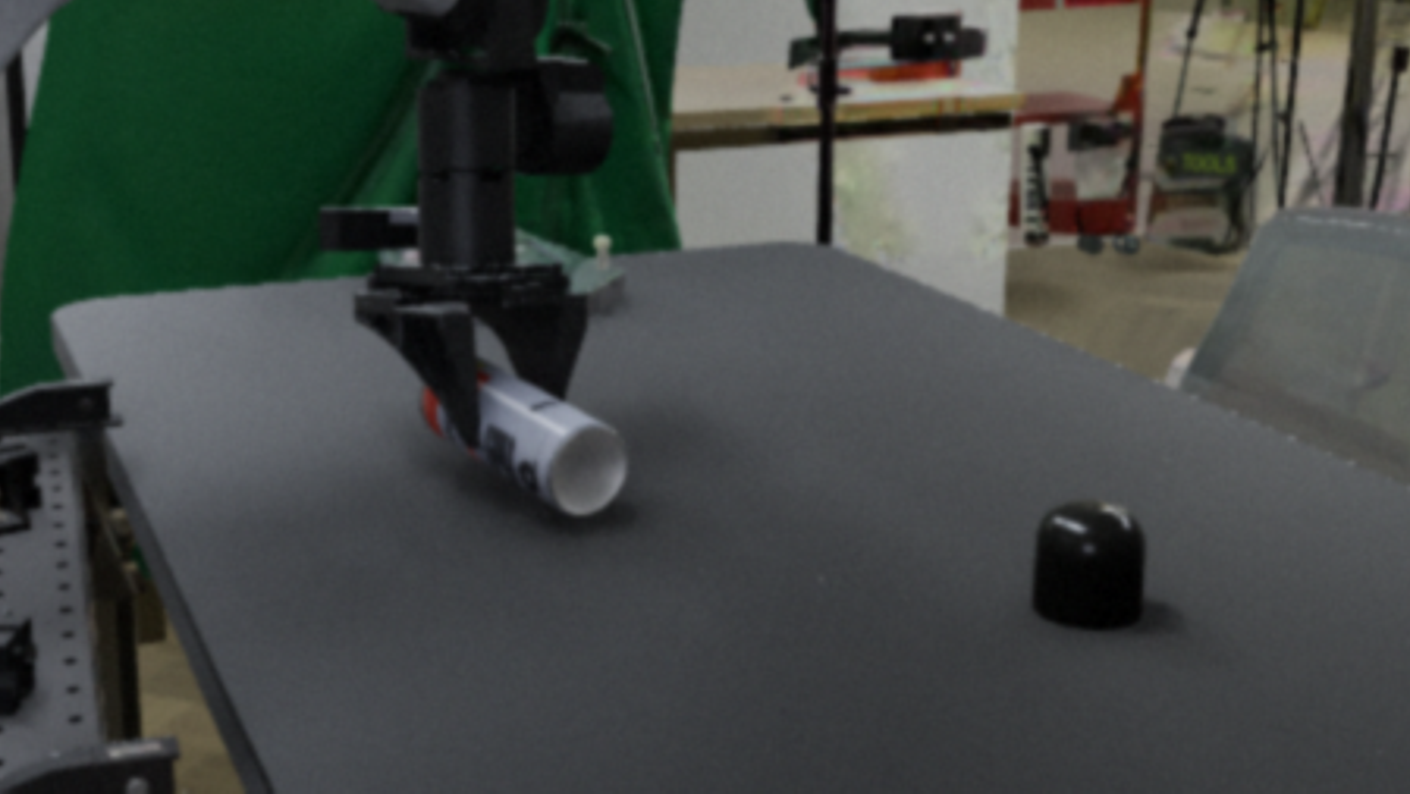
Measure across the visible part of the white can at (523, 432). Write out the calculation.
Real span ≈ 5.1 cm
Opposite edges: (501, 473), (546, 392)
Span in the image = √((546 − 501)² + (473 − 392)²) = 93 px
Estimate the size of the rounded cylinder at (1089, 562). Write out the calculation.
Real span ≈ 6.2 cm
Opposite edges: (1089, 498), (1089, 630)
Span in the image = 630 − 498 = 132 px
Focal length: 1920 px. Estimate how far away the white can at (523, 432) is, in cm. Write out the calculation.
Distance = focal length × real span / span in the image = 1920 × 5.1 / 93 = 105.3 cm
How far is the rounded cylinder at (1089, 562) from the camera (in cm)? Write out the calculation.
Distance = focal length × real span / span in the image = 1920 × 6.2 / 132 = 90.2 cm
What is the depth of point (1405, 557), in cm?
100.9
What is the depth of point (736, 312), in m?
1.51
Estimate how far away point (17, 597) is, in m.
0.90
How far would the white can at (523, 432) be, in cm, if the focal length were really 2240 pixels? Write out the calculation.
Distance = focal length × real span / span in the image = 2240 × 5.1 / 93 = 122.8 cm
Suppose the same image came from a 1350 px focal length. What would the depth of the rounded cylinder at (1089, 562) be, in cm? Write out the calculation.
Distance = focal length × real span / span in the image = 1350 × 6.2 / 132 = 63.4 cm
